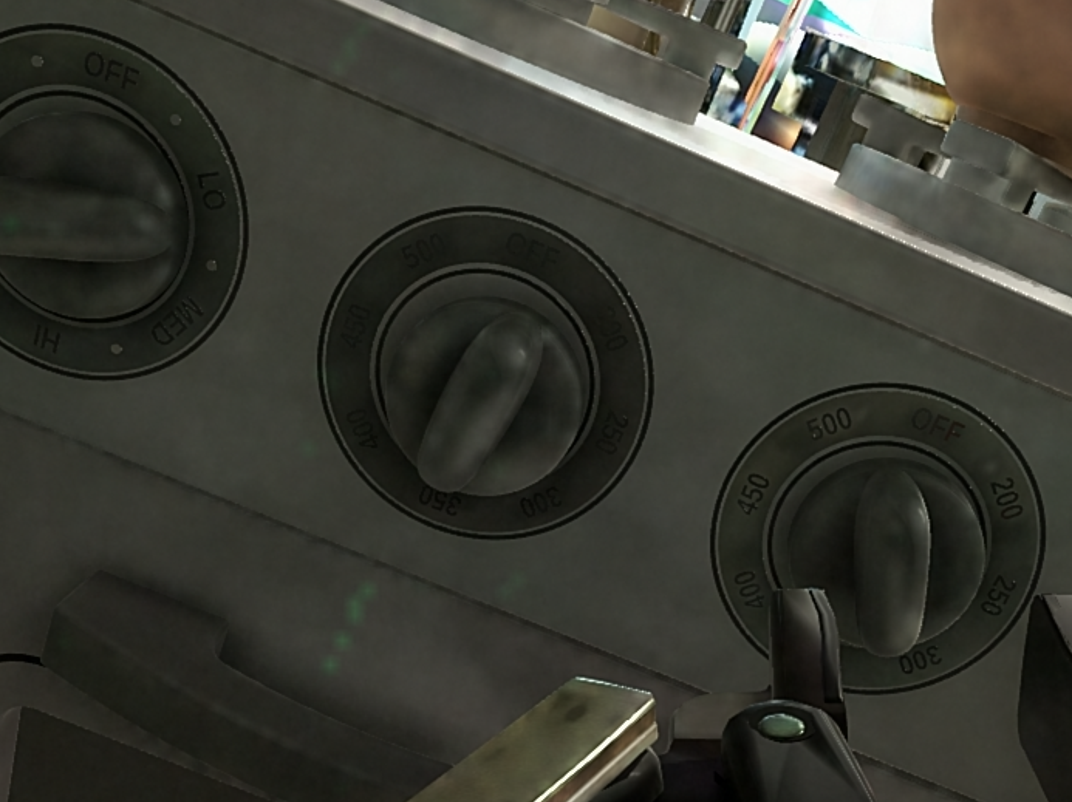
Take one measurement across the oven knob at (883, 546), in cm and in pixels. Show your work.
Actual size ≈ 3.4 cm
Opposite edges: (823, 479), (952, 622)
Apparent size = √((952 − 823)² + (622 − 479)²) = 193 px
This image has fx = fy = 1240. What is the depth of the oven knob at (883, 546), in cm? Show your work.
Distance from the camera = focal length × actual size ÷ apparent size = 1240 × 3.4 ÷ 193 = 21.8 cm
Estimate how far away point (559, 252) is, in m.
0.21
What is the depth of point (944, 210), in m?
0.27
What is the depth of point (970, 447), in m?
0.21
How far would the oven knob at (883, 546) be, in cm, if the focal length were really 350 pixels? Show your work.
Distance from the camera = focal length × actual size ÷ apparent size = 350 × 3.4 ÷ 193 = 6.2 cm
